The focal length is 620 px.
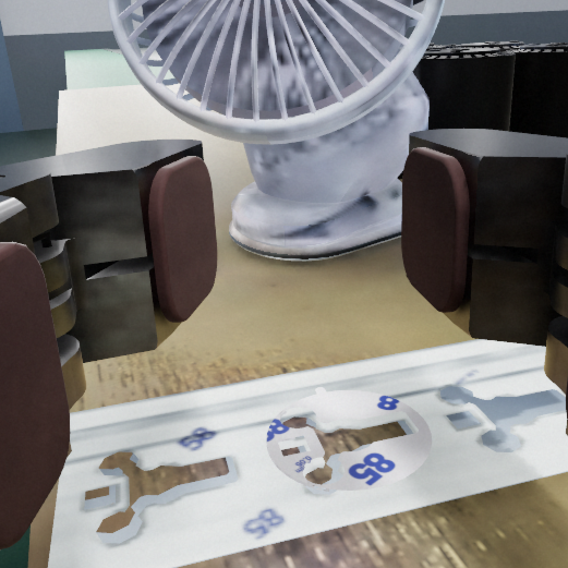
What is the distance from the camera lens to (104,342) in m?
0.111

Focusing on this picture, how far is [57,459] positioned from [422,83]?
0.320m

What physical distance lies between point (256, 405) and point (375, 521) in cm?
5.2

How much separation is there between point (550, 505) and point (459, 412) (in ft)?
0.116

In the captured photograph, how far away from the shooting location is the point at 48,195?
9.2 cm

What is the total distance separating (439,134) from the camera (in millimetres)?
135

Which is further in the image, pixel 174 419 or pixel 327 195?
pixel 327 195

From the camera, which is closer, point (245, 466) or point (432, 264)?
point (432, 264)

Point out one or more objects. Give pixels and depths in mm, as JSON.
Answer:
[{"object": "round white label", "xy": [364, 467], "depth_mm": 144}, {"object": "white desk fan", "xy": [229, 33], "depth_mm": 266}]

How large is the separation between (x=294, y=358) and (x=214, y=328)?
0.039 meters

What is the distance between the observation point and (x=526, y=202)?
10.2 cm

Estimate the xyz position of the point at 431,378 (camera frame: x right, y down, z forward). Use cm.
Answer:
(4.4, 2.8, 18.3)

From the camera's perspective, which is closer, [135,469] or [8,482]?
[8,482]

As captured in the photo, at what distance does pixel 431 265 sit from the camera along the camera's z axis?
0.122m

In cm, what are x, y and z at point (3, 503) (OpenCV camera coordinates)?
(-2.8, 2.2, 6.3)

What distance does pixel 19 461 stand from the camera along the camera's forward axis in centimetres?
6.6

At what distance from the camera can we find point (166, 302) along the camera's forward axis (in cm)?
11.4

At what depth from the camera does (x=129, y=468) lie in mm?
158
